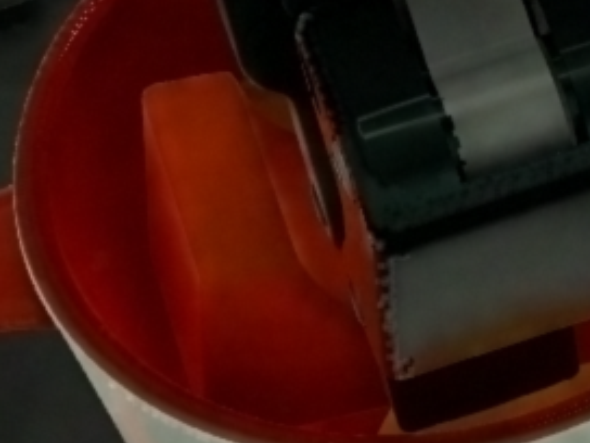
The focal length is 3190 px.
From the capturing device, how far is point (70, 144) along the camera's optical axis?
0.36 m

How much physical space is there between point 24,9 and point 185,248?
0.18 m

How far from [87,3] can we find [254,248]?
43 mm

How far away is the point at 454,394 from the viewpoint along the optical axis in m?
0.35

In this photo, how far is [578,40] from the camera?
0.26m

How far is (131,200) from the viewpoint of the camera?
37.5cm

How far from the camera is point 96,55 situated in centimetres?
36.4

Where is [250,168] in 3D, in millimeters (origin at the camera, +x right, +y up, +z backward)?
(-5, 6, -345)

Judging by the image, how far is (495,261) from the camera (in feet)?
0.88

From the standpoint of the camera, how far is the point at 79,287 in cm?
34.2

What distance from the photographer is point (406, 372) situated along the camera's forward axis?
0.30m

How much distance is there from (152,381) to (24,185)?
1.25 inches

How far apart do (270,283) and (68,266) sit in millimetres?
22

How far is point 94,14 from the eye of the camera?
363mm

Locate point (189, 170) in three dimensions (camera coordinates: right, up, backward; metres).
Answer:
(-0.011, 0.006, -0.345)

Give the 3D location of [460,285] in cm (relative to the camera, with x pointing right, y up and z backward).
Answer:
(1.4, -0.5, -27.3)
